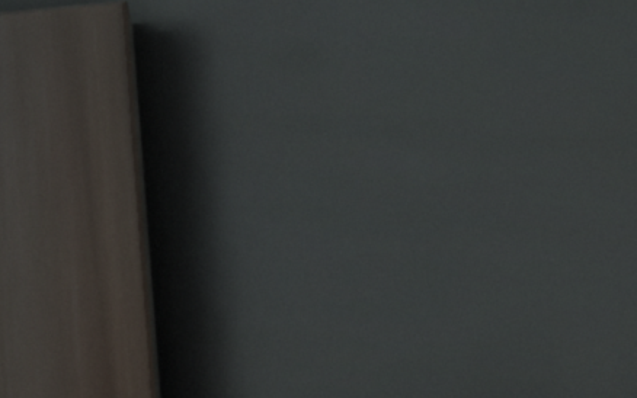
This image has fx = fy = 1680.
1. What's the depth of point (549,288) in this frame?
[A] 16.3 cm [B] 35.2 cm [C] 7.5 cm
[A]
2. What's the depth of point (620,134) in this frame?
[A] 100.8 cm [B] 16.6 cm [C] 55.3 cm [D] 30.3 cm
[B]
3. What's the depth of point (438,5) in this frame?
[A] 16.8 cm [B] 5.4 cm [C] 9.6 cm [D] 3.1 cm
[A]
